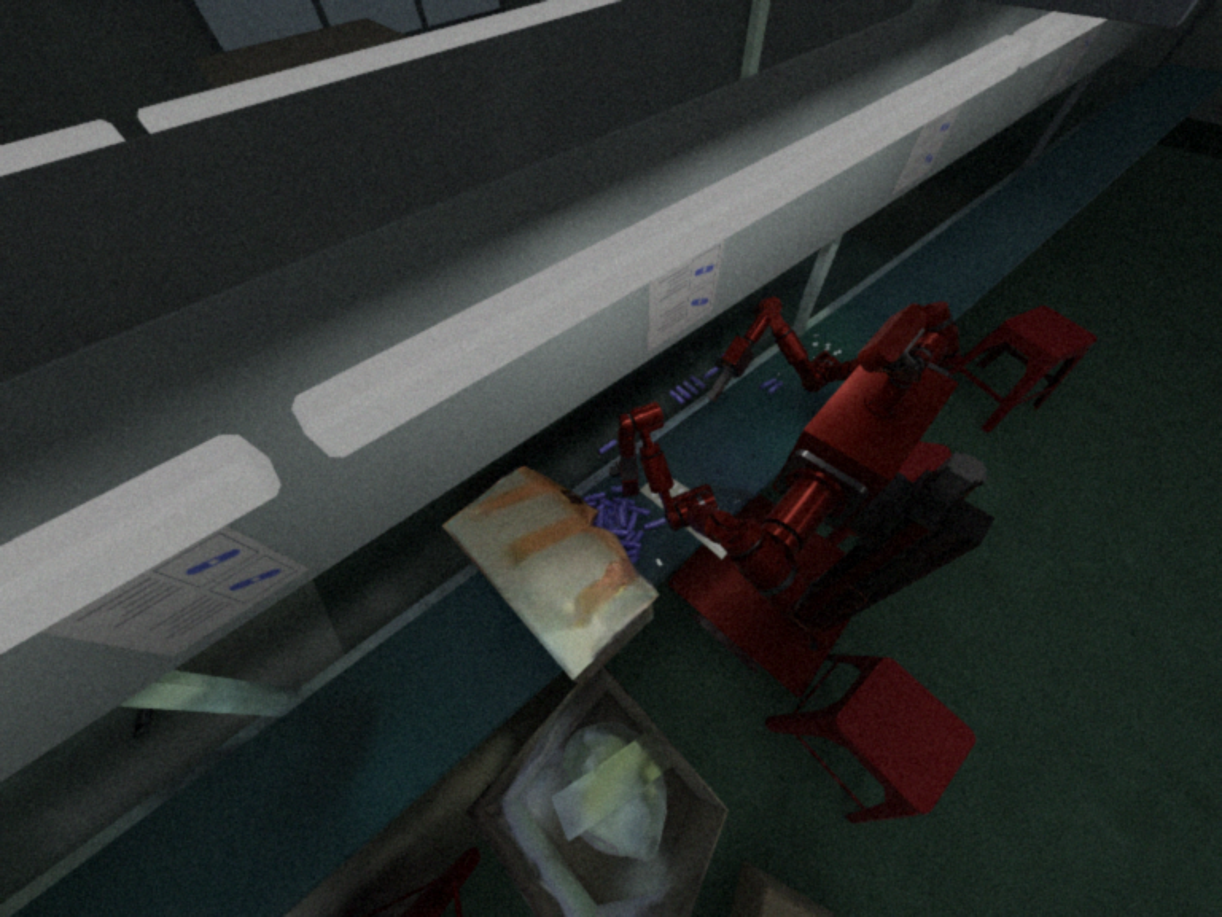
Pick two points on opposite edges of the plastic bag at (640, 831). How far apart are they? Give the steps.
True span ≈ 17.0 cm
Edges: (621, 805), (657, 853)
Span in the image = sqrt((657 - 621)^2 + (853 - 805)^2) = 60 px
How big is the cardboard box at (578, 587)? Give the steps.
True span ≈ 52.4 cm
Edges: (493, 485), (626, 643)
Span in the image = sqrt((626 - 493)^2 + (643 - 485)^2) = 207 px
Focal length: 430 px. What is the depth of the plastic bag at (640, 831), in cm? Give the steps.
Depth = focal length * true span / span in the image = 430 * 17.0 / 60 = 121.8 cm
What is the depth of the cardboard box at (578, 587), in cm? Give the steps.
Depth = focal length * true span / span in the image = 430 * 52.4 / 207 = 108.9 cm
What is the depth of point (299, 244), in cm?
86.7
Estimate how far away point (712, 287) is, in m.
0.969
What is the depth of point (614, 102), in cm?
110.3
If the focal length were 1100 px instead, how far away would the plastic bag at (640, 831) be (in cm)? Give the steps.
Depth = focal length * true span / span in the image = 1100 * 17.0 / 60 = 311.7 cm
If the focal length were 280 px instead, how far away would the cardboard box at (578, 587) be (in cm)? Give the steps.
Depth = focal length * true span / span in the image = 280 * 52.4 / 207 = 70.9 cm
